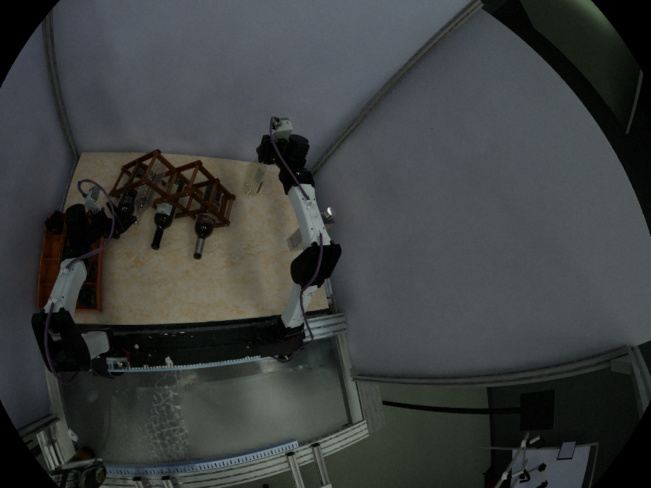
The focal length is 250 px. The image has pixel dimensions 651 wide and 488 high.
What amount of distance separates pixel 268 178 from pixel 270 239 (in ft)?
1.019

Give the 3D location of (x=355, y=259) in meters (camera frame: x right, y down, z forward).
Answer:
(0.126, 0.065, 1.029)

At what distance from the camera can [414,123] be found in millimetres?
753

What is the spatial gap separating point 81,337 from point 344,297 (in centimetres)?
96.9

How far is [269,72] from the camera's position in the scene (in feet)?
2.227

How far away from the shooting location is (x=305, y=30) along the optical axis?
1.803 feet

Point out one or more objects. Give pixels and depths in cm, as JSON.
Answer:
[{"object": "brown wooden wine rack", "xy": [192, 194], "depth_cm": 67.9}, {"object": "dark wine bottle", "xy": [167, 218], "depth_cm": 71.6}]

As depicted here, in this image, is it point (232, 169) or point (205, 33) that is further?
point (232, 169)

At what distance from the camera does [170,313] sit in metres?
0.706

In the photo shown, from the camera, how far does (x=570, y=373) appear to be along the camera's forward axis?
0.982 ft

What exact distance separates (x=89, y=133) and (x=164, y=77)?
431 mm

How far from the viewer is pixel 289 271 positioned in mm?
1006

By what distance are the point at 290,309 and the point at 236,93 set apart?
29.69 inches

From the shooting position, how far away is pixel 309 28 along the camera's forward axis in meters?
0.543

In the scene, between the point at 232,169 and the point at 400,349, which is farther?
the point at 232,169

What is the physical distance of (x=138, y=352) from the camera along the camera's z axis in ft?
1.939

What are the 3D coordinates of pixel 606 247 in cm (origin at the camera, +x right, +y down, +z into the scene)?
(59.2, 0.7, 28.1)
